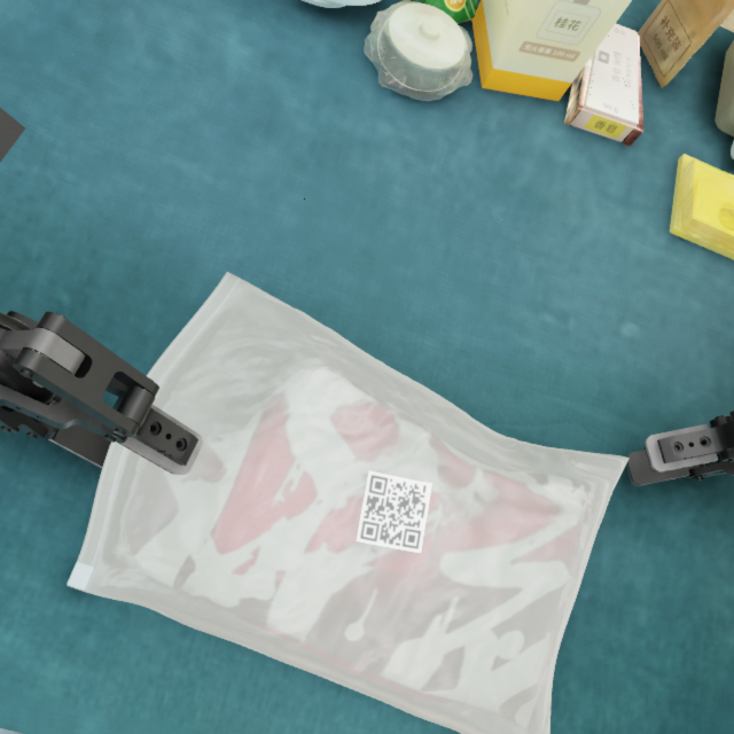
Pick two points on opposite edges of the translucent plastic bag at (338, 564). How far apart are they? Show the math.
Actual size ≈ 16.8 cm
Edges: (300, 668), (409, 377)
Size in pixels = √((409 − 300)² + (668 − 377)²) = 311 px
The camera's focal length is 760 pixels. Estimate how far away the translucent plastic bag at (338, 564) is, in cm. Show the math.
Depth = focal length × actual size ÷ size in pixels = 760 × 16.8 ÷ 311 = 41.1 cm
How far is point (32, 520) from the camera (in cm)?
40.2
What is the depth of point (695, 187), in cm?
60.8
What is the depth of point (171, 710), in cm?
39.2
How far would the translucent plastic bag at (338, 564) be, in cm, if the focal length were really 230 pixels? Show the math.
Depth = focal length × actual size ÷ size in pixels = 230 × 16.8 ÷ 311 = 12.4 cm
